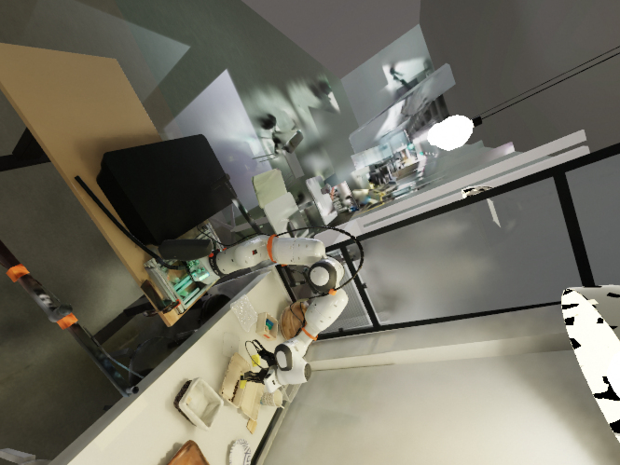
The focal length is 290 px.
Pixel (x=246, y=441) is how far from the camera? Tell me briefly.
Roughly 119.1 cm.
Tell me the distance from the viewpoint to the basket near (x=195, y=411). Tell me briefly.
Maybe 103.8 cm.
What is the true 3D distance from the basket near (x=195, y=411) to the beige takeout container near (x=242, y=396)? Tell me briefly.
28.6 cm or so.
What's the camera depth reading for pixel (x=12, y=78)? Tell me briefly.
Roughly 90.2 cm.
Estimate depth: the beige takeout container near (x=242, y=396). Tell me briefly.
It's roughly 127.3 cm from the lens.
